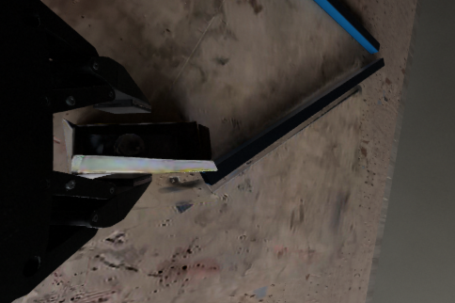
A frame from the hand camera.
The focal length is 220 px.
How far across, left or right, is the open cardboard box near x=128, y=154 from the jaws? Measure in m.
Maybe 0.071 meters to the left.

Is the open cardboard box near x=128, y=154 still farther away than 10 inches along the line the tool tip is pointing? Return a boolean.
False

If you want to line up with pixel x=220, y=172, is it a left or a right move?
I'd say right.

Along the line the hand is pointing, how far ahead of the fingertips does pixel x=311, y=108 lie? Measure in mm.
352 millimeters ahead.

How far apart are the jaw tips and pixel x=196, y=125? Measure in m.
approx 0.158 meters

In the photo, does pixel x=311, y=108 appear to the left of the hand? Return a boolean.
False

